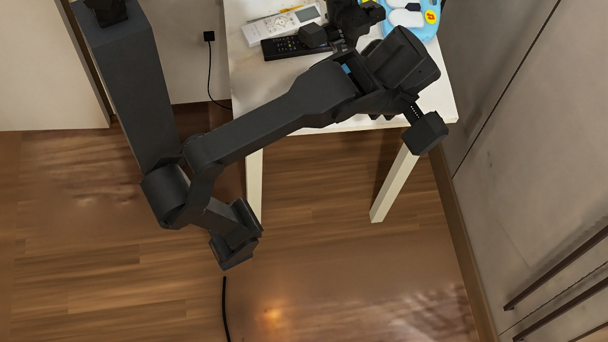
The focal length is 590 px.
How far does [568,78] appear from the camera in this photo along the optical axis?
1154mm

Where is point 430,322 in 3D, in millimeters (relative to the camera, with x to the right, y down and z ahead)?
(386, 464, 1795)

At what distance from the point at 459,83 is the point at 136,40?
91.9 centimetres

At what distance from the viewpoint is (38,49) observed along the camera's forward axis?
1.602 metres

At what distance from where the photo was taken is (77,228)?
6.082 ft

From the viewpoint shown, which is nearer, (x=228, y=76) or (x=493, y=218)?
(x=493, y=218)

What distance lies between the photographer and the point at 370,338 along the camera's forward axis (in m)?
1.764

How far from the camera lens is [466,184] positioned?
5.793 ft

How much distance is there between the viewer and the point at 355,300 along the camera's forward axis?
181.1cm

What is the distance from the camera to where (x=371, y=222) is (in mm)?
1915

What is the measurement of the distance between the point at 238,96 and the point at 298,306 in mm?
795

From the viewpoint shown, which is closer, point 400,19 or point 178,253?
point 400,19

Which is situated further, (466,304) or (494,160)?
(466,304)

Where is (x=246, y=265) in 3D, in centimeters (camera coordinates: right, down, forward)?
(-18.1, 29.4, 183.6)

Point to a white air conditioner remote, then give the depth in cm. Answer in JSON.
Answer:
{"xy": [271, 29], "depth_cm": 131.3}

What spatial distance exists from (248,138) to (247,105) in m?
0.543

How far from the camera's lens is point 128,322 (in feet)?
5.714

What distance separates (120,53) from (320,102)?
0.777m
